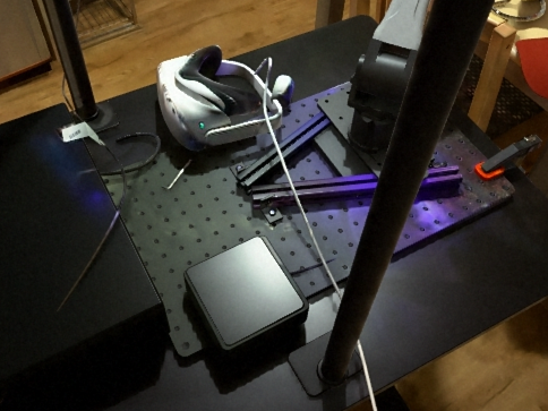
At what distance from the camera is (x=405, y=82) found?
0.789 metres

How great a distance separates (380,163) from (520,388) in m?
1.071

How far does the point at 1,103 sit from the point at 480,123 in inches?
65.01

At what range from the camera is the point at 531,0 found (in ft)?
4.402

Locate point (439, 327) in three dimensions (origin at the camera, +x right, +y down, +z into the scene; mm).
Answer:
(210, 154, 779)

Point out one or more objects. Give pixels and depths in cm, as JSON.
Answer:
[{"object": "headset", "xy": [195, 104], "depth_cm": 85.5}, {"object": "metal stand", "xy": [504, 1], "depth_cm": 131.6}, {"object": "small computer", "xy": [237, 285], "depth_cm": 74.3}]

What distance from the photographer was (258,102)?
888mm

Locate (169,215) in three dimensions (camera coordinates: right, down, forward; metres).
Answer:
(-0.145, 0.014, 0.844)

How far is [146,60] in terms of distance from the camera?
2.308 meters

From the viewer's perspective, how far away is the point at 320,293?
2.622 feet

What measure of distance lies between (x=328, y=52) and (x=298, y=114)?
173 mm

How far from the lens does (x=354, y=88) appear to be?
2.708 feet

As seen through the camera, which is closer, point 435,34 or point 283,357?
point 435,34

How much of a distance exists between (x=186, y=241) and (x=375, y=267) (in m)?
0.380

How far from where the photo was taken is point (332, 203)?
2.841ft

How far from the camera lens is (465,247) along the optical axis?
848 mm

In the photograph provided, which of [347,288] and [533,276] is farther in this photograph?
[533,276]

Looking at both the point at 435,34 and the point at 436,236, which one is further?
the point at 436,236
